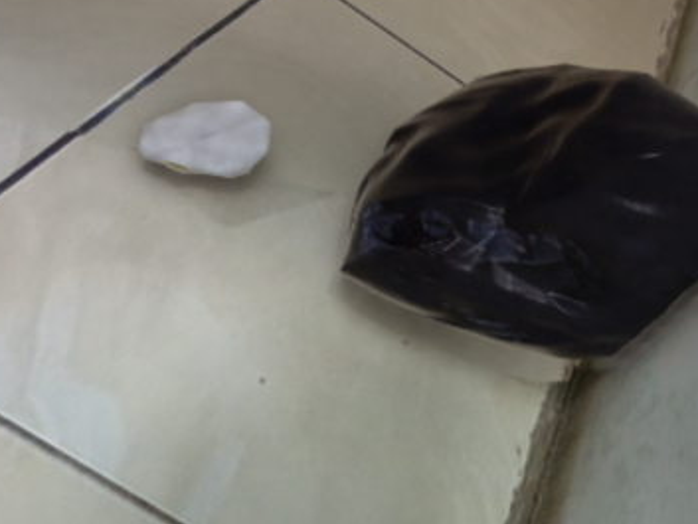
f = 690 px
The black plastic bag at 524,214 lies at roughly 347 mm from the camera.
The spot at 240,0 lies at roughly 520 mm from the camera.
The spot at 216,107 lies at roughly 420 mm from the camera.
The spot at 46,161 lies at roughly 388 mm from the camera.
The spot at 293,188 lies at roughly 438 mm from the camera.
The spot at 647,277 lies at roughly 337 mm from the camera.
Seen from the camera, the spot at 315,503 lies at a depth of 330 mm.
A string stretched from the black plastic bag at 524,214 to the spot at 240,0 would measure 292 mm.
